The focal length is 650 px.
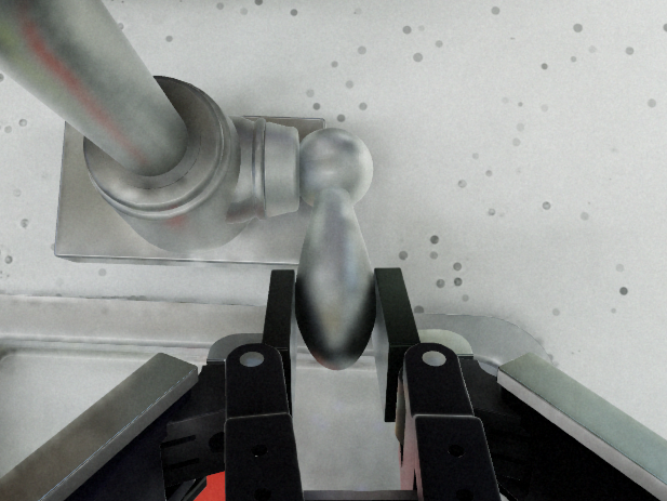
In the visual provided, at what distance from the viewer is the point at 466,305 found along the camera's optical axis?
23.4 centimetres

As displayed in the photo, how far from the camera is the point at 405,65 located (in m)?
0.242

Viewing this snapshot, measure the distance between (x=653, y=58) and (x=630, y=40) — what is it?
0.011 metres

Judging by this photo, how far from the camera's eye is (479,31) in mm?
243

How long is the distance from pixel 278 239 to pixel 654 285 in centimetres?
13.6

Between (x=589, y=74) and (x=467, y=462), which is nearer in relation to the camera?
(x=467, y=462)

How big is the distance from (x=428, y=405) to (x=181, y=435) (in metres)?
0.047

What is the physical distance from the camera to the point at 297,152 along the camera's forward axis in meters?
0.186

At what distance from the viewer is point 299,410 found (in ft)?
0.959

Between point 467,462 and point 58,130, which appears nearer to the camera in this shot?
point 467,462

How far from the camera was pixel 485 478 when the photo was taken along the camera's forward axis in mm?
98

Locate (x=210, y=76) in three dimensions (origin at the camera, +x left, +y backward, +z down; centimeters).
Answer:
(4.6, -24.0, -6.5)

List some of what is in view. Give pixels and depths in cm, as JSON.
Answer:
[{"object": "tap lever", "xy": [335, 241], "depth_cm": 16.8}]

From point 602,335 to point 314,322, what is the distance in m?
0.127

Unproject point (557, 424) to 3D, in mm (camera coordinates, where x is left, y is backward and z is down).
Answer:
(-40, -118, 31)

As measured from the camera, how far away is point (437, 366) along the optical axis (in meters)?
0.129

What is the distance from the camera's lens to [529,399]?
12.3cm

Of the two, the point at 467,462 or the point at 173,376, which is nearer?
the point at 467,462
